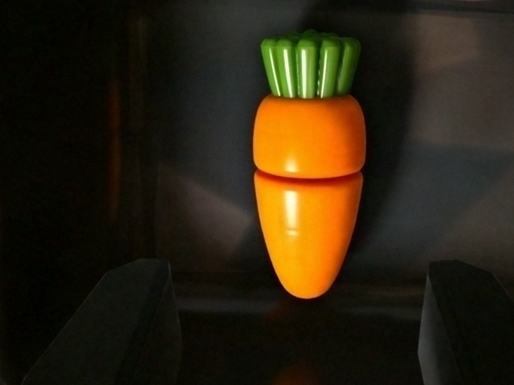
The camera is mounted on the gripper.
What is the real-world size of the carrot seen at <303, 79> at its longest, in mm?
88 mm
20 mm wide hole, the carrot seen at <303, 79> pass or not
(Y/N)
N
